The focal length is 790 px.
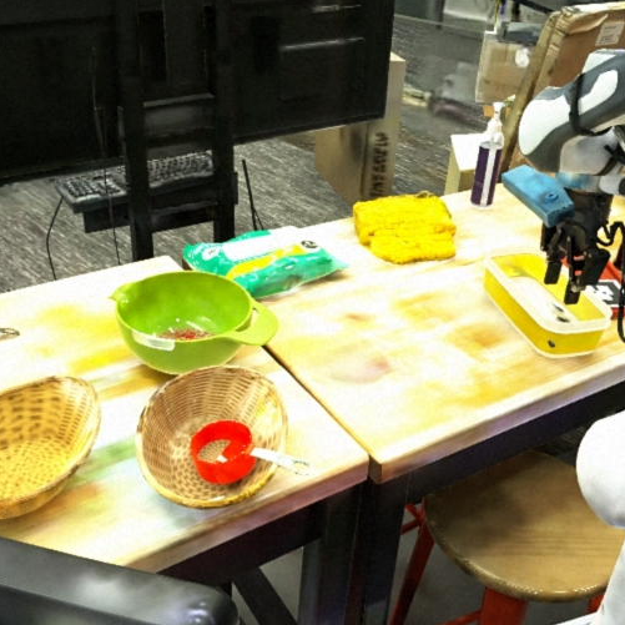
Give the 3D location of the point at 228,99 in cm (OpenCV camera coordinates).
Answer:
(-22.8, -58.2, 214.1)

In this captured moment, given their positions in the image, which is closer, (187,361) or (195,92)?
(187,361)

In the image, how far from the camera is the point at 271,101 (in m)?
2.281

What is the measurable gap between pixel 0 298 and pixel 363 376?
0.585m

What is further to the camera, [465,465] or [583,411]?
[583,411]

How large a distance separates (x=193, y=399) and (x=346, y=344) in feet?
0.973

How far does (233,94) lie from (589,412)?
1.411 metres

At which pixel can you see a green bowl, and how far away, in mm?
(210, 301), 1166 mm

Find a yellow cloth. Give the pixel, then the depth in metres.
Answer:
(418,240), 1.431 metres

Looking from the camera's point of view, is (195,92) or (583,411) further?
(195,92)

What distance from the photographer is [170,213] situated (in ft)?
7.237

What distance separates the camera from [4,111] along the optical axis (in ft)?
6.202

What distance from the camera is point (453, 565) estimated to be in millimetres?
2059

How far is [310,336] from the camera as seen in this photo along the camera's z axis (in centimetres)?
118.8

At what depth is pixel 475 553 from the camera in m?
1.250

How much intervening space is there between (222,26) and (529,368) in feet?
4.379

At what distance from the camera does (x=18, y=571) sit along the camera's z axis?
1.221 feet

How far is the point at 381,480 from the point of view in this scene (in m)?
0.979

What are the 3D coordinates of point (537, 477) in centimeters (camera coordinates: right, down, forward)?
(39.9, 29.3, 140.6)
